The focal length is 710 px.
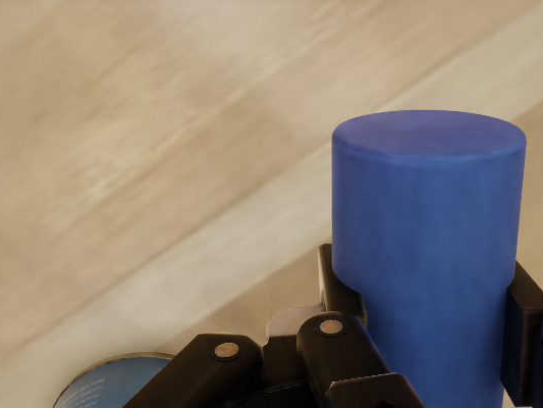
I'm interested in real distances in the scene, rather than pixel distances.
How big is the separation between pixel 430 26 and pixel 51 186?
4.89 inches

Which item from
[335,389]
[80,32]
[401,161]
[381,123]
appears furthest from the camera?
[80,32]

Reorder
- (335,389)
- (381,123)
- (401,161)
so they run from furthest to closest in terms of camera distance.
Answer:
(381,123), (401,161), (335,389)

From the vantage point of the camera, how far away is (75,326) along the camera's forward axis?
238 millimetres

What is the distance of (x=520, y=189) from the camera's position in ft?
0.443

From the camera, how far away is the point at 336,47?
206 millimetres

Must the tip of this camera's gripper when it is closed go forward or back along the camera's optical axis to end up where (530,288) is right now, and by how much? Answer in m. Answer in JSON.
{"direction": "back", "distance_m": 0.030}

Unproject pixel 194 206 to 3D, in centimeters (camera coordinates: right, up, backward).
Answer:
(-2.4, -0.1, -22.3)

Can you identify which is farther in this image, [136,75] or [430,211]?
[136,75]

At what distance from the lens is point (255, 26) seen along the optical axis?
0.203 meters

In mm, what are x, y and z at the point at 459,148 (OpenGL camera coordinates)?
(34, 10, -128)

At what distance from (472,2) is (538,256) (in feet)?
0.280

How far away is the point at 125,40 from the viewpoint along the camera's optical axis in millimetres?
204

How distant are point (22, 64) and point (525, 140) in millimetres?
144

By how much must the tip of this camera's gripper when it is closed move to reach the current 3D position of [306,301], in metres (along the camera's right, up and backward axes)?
(-0.021, -0.015, -0.067)

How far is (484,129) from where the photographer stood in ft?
0.459

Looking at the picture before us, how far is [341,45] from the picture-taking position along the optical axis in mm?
206

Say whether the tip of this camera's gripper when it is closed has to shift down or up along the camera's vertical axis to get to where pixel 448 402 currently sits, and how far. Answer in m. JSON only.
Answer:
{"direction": "down", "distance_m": 0.022}

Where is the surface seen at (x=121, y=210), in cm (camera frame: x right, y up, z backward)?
(-4.7, -0.2, -22.3)

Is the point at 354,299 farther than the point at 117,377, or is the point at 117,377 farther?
the point at 117,377

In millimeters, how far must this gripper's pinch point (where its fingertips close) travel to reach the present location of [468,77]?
73

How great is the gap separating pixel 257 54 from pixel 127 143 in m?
0.048

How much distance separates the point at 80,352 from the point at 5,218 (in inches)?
2.09

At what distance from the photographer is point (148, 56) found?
20.6 centimetres

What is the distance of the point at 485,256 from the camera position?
0.132 meters

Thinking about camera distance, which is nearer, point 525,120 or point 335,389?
point 335,389

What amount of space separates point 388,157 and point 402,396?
4.6cm
